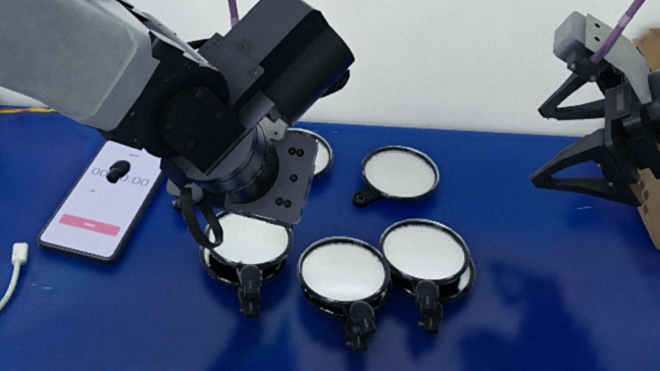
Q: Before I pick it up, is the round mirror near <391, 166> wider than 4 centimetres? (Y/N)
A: Y
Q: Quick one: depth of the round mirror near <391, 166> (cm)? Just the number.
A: 77.1
